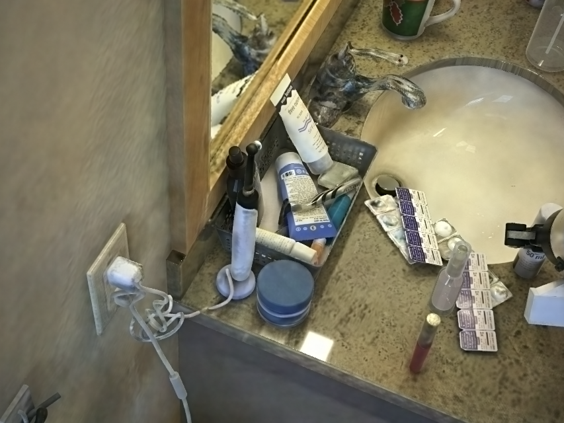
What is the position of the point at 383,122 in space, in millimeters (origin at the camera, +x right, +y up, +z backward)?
(168, 147, -1503)

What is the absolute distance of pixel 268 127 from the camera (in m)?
1.269

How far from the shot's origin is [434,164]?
1533mm

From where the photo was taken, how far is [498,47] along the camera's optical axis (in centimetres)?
150.9

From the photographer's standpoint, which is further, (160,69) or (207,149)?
(207,149)

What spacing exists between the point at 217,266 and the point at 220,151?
0.163 m

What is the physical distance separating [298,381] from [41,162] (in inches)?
25.37

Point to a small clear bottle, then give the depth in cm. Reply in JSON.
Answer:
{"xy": [446, 293], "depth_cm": 113.1}

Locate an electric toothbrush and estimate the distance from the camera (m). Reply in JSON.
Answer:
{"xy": [242, 266], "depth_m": 1.140}

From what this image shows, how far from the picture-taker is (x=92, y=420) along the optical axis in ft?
3.455

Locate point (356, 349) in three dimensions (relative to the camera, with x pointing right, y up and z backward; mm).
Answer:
(93, -172, -1134)

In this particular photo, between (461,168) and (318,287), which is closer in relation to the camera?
(318,287)

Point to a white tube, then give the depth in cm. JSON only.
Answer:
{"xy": [304, 128], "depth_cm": 124.8}

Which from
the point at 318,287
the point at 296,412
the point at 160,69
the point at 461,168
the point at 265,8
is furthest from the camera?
the point at 461,168

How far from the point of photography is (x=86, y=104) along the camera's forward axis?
737mm

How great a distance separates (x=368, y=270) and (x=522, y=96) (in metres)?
0.496

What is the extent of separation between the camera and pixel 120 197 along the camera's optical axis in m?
0.884

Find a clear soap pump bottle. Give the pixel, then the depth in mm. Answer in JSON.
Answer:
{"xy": [556, 39], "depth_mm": 1425}

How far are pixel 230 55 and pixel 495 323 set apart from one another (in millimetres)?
485

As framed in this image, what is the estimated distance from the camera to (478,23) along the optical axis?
154.4cm

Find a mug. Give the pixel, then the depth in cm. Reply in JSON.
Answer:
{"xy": [396, 14], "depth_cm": 146.1}

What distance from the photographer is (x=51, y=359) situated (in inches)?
34.04
